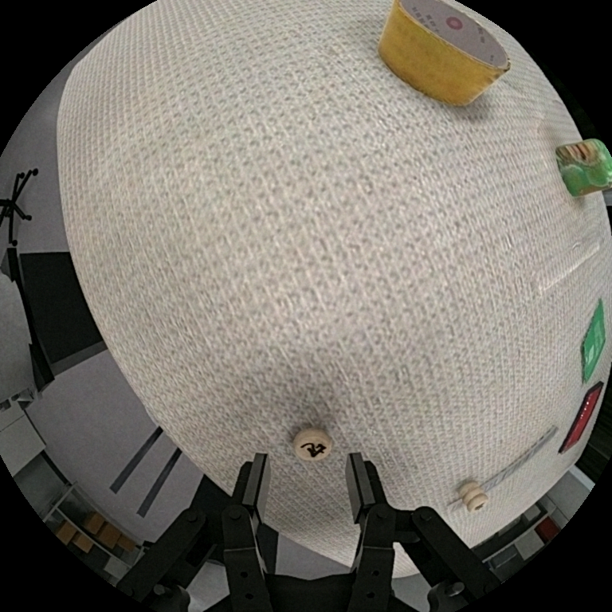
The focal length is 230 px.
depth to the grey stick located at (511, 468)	15.4cm
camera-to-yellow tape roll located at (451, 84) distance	7.9cm
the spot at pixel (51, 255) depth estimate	16.9cm
